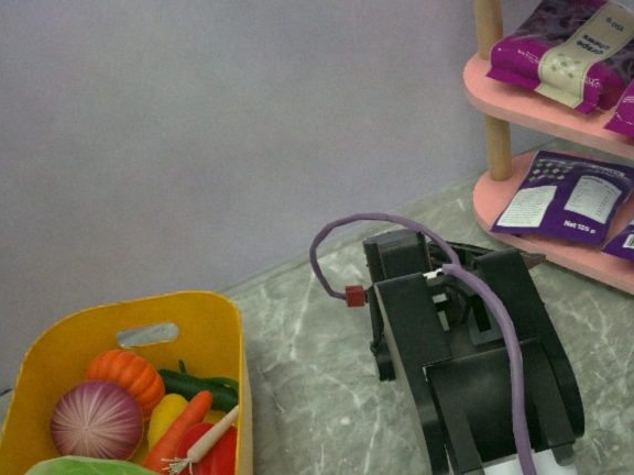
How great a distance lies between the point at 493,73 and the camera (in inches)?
38.84

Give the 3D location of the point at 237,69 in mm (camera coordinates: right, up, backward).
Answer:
(-87, 182, -1036)

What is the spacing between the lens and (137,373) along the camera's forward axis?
37.12 inches

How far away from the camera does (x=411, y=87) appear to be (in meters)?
1.140

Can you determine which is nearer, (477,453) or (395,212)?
(477,453)

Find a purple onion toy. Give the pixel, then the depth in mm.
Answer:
(107,424), 913 mm

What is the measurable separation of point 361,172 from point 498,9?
26.5 cm

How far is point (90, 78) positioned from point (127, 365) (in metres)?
0.293

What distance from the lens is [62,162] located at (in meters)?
1.009

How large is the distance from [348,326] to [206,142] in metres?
0.259

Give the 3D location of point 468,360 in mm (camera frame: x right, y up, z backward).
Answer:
(87, -71, -546)

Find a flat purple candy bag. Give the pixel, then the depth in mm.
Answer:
[585, 200], 1058 mm

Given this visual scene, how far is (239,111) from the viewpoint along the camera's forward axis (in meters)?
1.063

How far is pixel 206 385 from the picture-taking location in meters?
0.974

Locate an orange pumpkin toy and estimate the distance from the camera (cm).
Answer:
(106, 369), 94.5 cm

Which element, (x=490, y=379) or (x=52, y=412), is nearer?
(x=490, y=379)

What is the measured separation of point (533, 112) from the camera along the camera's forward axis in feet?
3.144

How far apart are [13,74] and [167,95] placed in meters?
0.158

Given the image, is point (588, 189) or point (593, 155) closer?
point (588, 189)

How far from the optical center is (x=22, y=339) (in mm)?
1098

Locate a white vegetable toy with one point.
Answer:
(211, 435)
